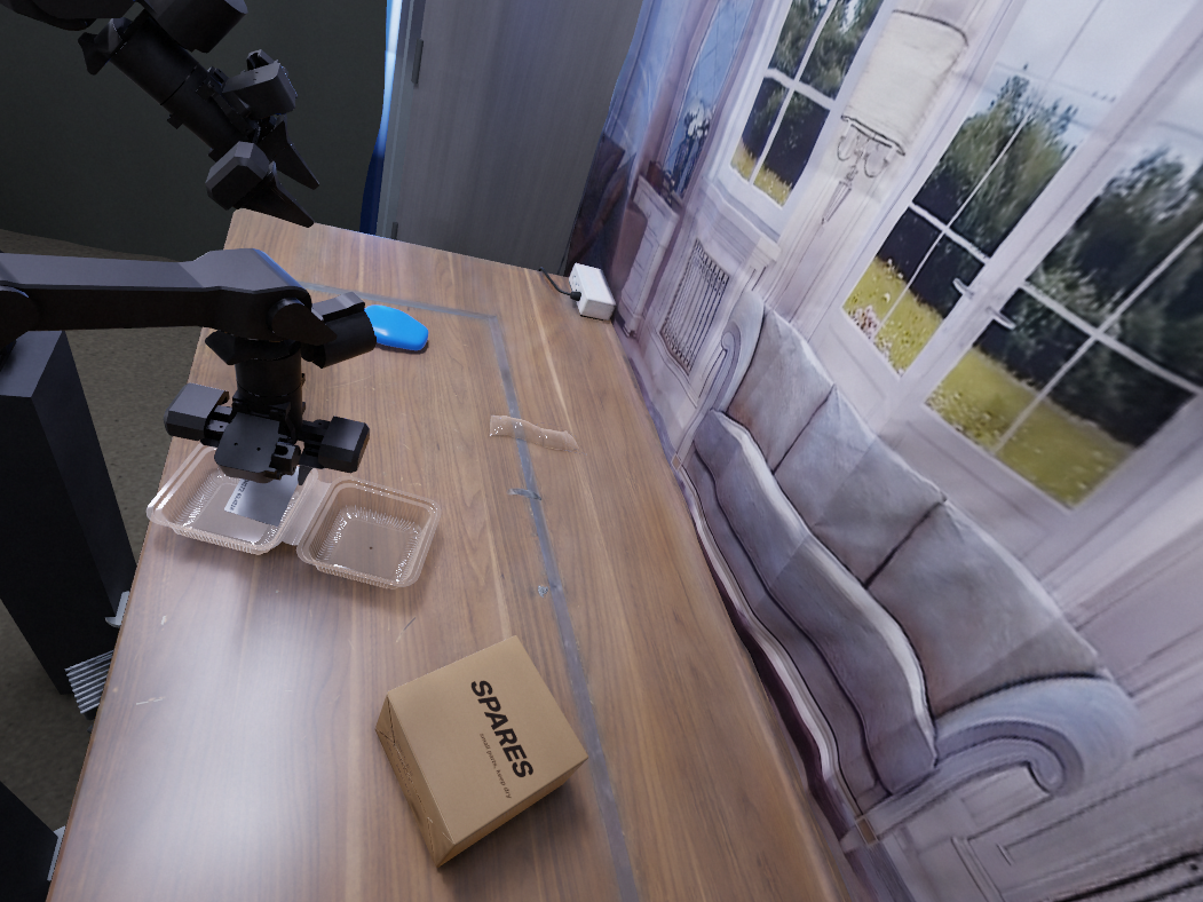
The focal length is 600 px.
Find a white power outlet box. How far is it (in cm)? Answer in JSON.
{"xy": [592, 303], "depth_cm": 129.9}
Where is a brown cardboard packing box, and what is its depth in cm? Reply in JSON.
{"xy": [438, 734], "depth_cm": 57.1}
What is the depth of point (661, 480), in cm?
106.0
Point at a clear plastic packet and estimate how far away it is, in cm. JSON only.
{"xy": [522, 430], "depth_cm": 99.3}
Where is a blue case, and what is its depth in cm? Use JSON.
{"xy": [396, 321], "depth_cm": 103.1}
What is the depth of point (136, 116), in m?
1.89
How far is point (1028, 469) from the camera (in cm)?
53.1
